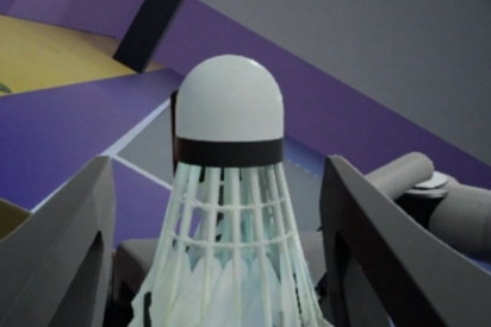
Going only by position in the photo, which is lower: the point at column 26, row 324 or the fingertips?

the point at column 26, row 324

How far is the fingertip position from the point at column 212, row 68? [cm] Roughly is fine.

3 cm

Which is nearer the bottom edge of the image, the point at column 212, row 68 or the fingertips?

the fingertips

